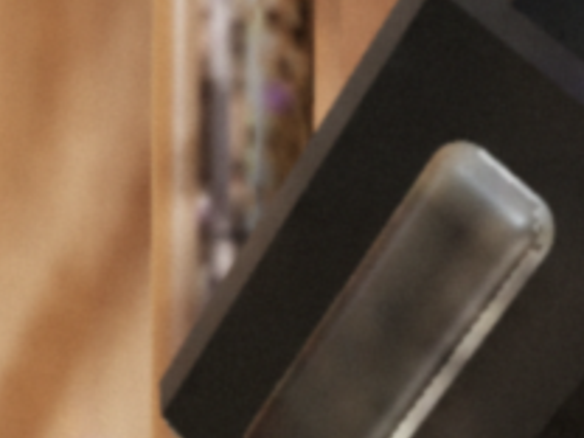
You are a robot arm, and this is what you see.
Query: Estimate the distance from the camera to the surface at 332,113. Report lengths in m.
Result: 0.062
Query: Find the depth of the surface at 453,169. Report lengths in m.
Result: 0.056
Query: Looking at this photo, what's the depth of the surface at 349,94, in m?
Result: 0.061
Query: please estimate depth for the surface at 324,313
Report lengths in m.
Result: 0.061
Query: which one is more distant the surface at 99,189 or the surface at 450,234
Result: surface at 99,189
